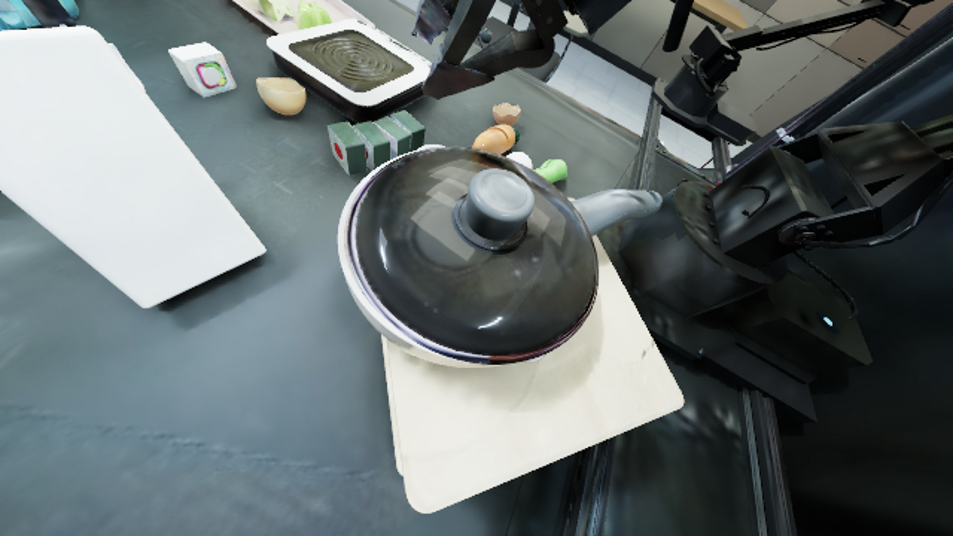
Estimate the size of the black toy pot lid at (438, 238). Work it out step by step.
Physical span ≈ 10.9 cm
Opposite edges: (356, 197), (589, 314)
Apparent span = √((589 − 356)² + (314 − 197)²) = 261 px
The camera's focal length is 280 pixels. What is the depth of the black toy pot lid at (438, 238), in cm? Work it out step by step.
Distance = focal length × physical span ÷ apparent span = 280 × 10.9 ÷ 261 = 11.7 cm
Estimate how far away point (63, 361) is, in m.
0.17
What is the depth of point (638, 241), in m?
0.29
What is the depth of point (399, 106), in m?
0.36
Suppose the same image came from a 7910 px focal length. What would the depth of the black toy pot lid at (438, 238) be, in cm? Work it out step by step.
Distance = focal length × physical span ÷ apparent span = 7910 × 10.9 ÷ 261 = 330.3 cm
